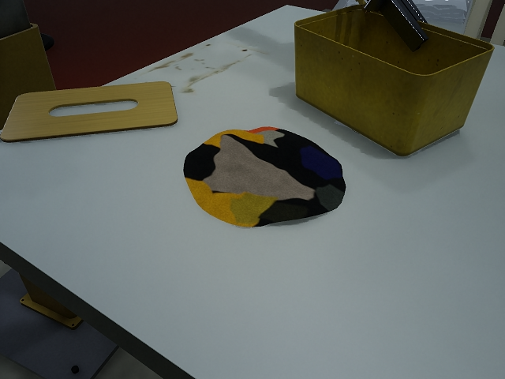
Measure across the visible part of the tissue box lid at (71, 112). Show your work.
Physical size ≈ 20.7 cm
Opposite edges: (7, 119), (174, 101)
Size in pixels = √((174 − 7)² + (119 − 101)²) = 168 px
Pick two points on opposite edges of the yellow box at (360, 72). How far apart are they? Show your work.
Physical size ≈ 22.1 cm
Opposite edges: (294, 52), (470, 107)
Size in pixels = √((470 − 294)² + (107 − 52)²) = 184 px
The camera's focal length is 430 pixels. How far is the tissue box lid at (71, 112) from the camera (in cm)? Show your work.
Distance = focal length × physical size / size in pixels = 430 × 20.7 / 168 = 53.0 cm
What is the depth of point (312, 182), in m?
0.439
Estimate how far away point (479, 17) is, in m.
1.000
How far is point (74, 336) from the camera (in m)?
1.094
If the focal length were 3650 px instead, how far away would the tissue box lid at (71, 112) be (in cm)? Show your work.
Distance = focal length × physical size / size in pixels = 3650 × 20.7 / 168 = 449.7 cm
